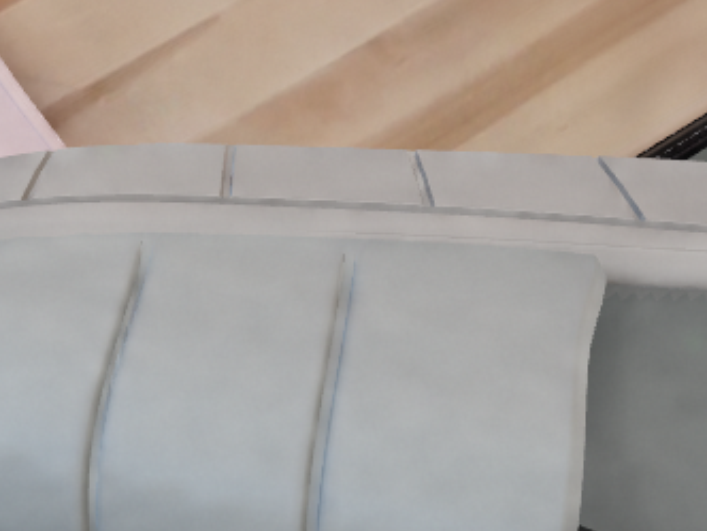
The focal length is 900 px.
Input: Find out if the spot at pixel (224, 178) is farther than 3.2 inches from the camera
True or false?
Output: True.
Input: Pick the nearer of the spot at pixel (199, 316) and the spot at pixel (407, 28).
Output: The spot at pixel (199, 316).
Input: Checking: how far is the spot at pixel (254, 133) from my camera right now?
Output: Approximately 16 inches.
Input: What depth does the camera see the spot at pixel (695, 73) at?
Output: Approximately 20 inches.
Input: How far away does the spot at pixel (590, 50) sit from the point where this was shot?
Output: Approximately 19 inches.
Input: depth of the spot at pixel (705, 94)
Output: Approximately 20 inches.
